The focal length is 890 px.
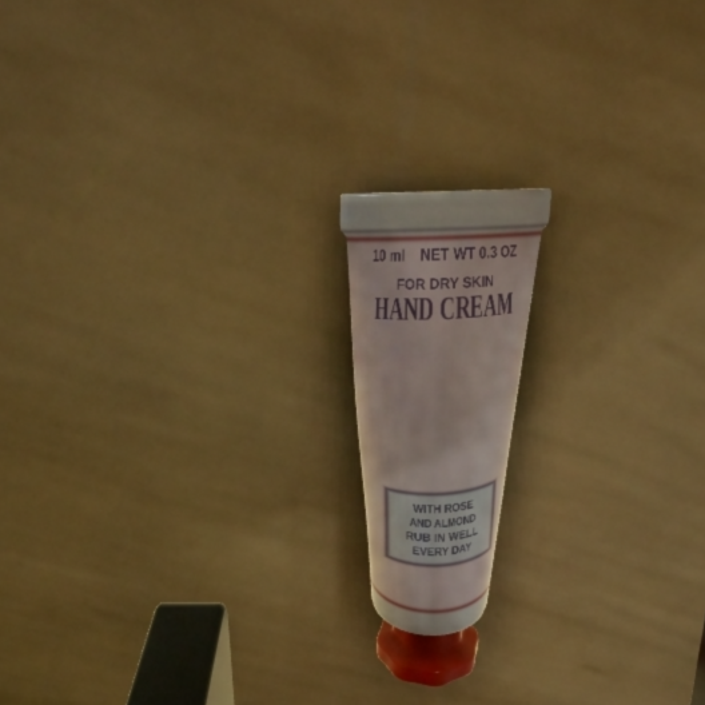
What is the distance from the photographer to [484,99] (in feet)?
0.394

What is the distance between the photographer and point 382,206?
4.82 inches

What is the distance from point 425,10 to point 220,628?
0.261 feet

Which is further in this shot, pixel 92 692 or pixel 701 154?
pixel 92 692

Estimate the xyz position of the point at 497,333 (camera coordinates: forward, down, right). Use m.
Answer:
(0.129, -0.003, 0.021)

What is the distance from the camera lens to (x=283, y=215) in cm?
12.9

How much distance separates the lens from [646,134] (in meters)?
0.122

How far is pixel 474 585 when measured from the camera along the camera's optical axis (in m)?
0.141

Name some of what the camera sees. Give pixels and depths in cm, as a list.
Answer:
- pink tube (470,286): 12.7 cm

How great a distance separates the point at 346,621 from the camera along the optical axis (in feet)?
0.549

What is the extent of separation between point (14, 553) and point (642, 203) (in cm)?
12.2

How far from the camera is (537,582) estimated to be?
162 millimetres

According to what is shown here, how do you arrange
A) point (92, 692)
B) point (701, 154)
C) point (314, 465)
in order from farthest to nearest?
point (92, 692)
point (314, 465)
point (701, 154)

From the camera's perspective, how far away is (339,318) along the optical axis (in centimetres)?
13.7

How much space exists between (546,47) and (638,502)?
0.079 m

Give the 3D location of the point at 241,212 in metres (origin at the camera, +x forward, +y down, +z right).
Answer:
(0.129, -0.020, -0.016)

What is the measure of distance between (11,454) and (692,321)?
0.368 feet

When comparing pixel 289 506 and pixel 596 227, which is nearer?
pixel 596 227
